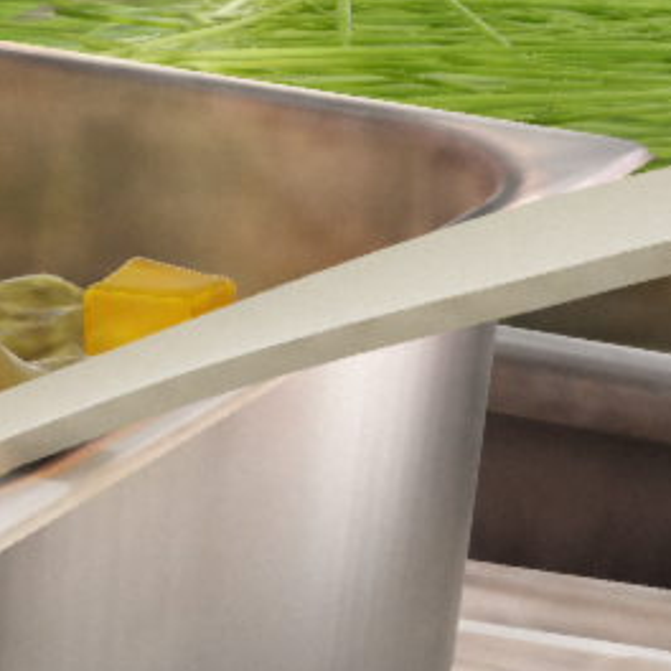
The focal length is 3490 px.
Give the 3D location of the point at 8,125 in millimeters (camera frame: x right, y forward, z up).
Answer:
(-60, 650, 39)

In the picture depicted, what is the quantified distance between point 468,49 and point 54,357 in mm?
290

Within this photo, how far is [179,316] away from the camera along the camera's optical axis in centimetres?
59.8

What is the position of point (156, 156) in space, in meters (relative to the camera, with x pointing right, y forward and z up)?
(-0.033, 0.638, 0.033)

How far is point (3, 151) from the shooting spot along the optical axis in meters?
0.65

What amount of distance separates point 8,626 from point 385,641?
13.5cm

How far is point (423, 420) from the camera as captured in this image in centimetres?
56.0

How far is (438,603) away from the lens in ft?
1.92

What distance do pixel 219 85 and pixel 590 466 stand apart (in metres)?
0.13

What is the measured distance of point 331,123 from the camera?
62.2 centimetres

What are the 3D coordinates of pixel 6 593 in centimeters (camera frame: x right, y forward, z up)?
(-4.1, 43.9, -3.2)

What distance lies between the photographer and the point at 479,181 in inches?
23.50

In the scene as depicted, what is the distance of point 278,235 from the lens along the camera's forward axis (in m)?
0.63

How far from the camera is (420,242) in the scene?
426mm

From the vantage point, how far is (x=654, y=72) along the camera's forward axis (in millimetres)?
904
